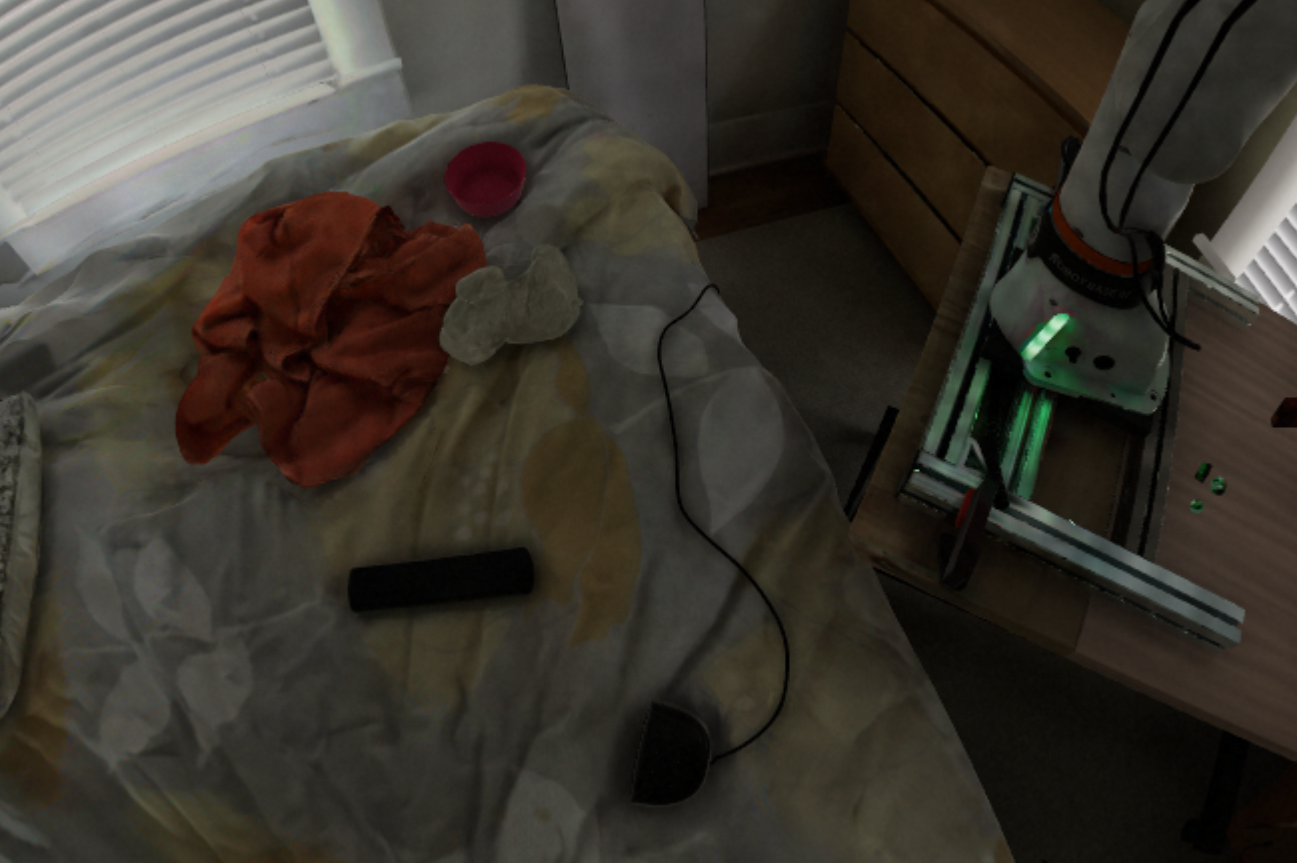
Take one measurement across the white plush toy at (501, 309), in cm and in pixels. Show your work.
Physical size ≈ 17.5 cm
Edges: (439, 334), (575, 280)
Apparent size = sqrt((575 - 439)^2 + (334 - 280)^2) = 146 px
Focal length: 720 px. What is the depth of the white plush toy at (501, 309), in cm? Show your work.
Depth = focal length * physical size / apparent size = 720 * 17.5 / 146 = 86.3 cm
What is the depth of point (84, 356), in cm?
88.5
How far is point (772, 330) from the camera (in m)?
1.732
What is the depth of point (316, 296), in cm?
83.1
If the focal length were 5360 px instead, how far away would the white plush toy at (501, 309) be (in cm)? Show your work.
Depth = focal length * physical size / apparent size = 5360 * 17.5 / 146 = 642.5 cm
